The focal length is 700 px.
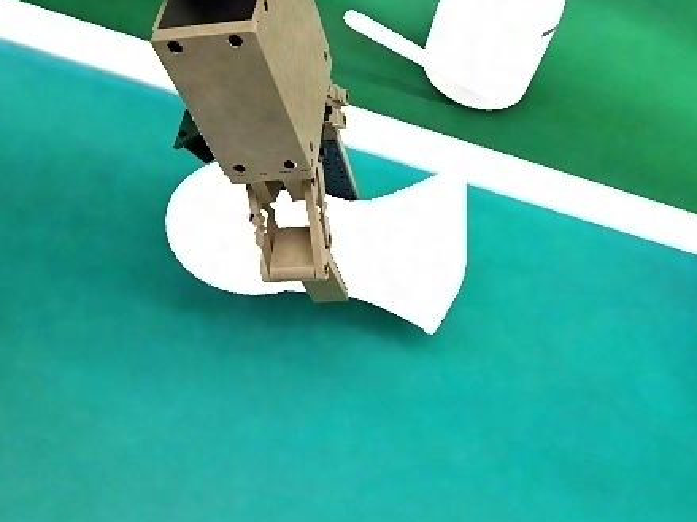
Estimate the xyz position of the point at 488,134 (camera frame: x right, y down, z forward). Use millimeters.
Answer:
(119, -108, 586)

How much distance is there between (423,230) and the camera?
1.308 feet

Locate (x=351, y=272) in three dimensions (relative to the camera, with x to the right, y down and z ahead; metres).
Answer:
(0.002, 0.006, 0.406)

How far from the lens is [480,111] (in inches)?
23.57

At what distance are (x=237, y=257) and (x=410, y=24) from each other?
1.144ft

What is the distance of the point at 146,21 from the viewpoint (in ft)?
1.929

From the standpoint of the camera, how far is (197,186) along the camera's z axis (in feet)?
1.390

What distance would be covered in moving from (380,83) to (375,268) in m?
0.249

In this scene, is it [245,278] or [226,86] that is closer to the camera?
[226,86]

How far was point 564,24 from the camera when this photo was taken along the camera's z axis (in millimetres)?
691

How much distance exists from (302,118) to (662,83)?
19.94 inches

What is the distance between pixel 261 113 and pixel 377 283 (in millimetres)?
145

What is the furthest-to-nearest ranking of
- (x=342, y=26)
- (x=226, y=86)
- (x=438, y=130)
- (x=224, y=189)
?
1. (x=342, y=26)
2. (x=438, y=130)
3. (x=224, y=189)
4. (x=226, y=86)

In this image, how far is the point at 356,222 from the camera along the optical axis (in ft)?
1.394

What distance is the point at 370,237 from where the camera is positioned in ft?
1.366

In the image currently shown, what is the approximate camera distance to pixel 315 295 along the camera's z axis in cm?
40.2

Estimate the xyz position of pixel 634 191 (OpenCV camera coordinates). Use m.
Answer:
(0.246, -0.060, 0.578)

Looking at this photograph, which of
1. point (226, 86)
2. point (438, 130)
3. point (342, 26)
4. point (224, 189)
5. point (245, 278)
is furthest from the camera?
point (342, 26)

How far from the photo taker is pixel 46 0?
581 millimetres

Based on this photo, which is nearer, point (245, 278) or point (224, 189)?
point (245, 278)

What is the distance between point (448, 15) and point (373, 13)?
0.365 ft

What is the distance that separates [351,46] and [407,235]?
27.4 cm

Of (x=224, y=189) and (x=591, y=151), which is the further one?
(x=591, y=151)
